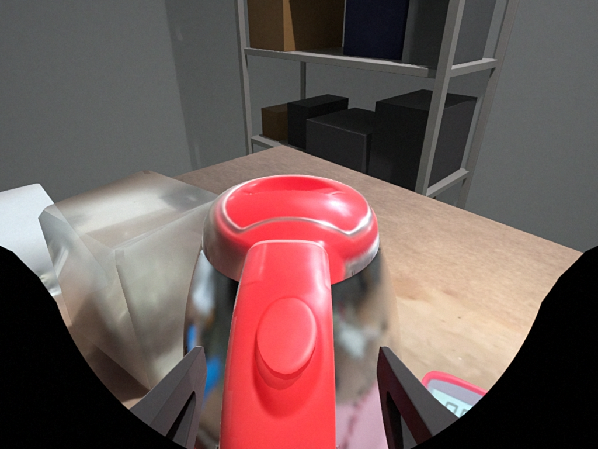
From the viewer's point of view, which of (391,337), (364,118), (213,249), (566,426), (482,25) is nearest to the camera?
(566,426)

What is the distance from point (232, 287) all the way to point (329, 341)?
6.4 cm

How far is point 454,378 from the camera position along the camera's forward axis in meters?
0.297

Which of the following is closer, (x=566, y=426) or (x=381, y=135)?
(x=566, y=426)

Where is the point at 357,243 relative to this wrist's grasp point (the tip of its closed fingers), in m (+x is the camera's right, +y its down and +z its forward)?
(0.030, -0.041, 0.031)

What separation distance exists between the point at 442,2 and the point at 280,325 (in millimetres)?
1185

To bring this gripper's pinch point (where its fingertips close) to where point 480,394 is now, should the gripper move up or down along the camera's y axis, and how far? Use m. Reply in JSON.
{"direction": "down", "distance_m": 0.086}

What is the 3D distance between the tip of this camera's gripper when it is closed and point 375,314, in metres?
0.061

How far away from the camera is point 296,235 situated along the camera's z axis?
0.159m

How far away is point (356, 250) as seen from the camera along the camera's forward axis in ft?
0.537

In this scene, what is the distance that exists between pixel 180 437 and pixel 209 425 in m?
0.096

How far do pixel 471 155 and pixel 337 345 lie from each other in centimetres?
148.1

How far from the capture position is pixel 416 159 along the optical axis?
1250 millimetres

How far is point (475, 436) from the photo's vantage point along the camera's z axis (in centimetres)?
1.5

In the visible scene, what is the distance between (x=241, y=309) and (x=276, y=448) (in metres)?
0.042

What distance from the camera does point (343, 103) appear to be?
174.1 cm

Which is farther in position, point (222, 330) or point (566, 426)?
point (222, 330)

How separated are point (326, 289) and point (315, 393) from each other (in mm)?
37

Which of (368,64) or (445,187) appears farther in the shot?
(445,187)

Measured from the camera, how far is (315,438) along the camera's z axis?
0.100 m

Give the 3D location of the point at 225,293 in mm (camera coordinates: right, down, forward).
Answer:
(-34, 32, 167)

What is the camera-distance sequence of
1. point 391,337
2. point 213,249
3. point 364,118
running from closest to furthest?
1. point 213,249
2. point 391,337
3. point 364,118

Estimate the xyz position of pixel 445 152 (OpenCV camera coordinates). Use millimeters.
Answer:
(540, -264, 1318)

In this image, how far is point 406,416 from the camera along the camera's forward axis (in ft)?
0.332

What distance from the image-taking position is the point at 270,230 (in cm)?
16.1

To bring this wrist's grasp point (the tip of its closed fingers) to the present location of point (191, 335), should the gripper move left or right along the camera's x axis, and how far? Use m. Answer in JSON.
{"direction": "left", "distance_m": 0.055}

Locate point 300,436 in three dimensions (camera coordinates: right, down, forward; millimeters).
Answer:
(0, 59, 100)
